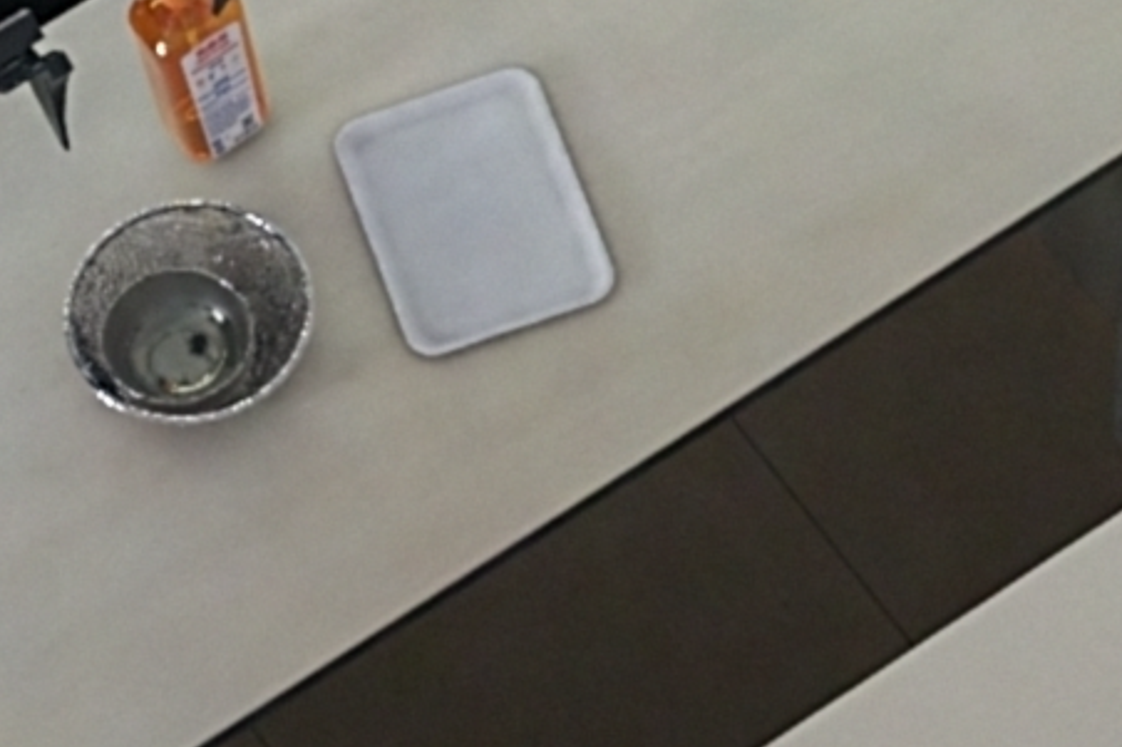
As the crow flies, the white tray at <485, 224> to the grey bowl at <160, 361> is 1 ft.
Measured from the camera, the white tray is 14 ft away.
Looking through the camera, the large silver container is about 14 ft away.
